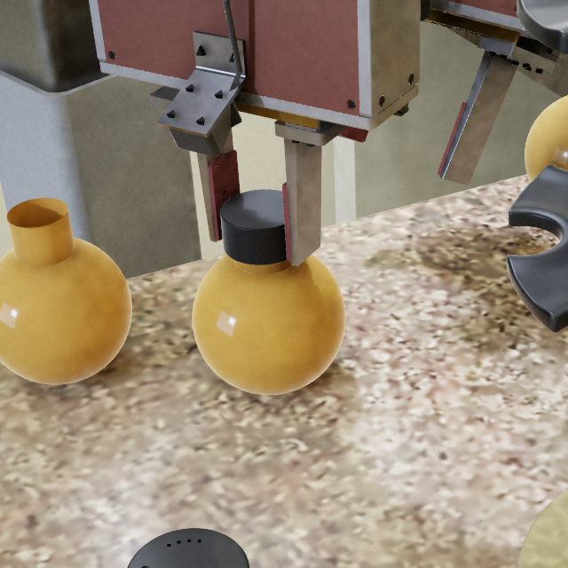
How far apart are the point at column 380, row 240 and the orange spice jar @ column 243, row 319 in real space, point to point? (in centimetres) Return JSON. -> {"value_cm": 19.3}
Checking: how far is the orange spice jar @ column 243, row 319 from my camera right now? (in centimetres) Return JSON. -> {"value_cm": 55.5}
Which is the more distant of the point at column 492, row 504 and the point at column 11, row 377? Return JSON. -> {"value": "point at column 11, row 377"}
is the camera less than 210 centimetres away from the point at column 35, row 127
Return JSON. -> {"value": true}
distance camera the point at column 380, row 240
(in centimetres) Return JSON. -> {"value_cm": 72.4}
